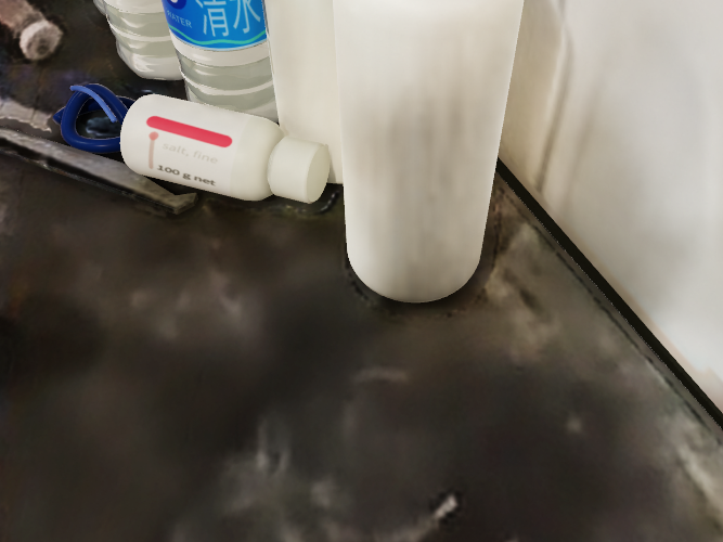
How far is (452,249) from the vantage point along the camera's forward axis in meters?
0.319

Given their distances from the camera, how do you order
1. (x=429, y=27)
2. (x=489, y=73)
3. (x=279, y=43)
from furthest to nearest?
(x=279, y=43) → (x=489, y=73) → (x=429, y=27)

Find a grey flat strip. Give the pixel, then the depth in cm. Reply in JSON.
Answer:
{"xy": [141, 186], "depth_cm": 39.3}

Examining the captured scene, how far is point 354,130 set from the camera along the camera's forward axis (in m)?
0.276

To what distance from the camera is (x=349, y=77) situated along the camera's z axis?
25.8 centimetres

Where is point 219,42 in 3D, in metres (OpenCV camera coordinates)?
(-0.071, -0.114, 0.365)

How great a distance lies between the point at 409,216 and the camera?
29.6cm

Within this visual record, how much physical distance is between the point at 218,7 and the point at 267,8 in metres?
0.035

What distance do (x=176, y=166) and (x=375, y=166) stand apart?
0.134 m

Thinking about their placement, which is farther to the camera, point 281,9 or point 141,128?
point 141,128

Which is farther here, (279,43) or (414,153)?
(279,43)

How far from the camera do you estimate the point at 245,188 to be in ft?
1.198

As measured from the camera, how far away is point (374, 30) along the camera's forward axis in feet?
0.758

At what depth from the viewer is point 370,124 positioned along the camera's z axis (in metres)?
0.265

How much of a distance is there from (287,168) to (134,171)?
0.090m

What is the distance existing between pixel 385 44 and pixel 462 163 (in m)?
0.061

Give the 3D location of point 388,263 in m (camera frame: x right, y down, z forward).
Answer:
(0.012, -0.004, 0.326)

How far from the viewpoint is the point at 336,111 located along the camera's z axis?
35.2 cm
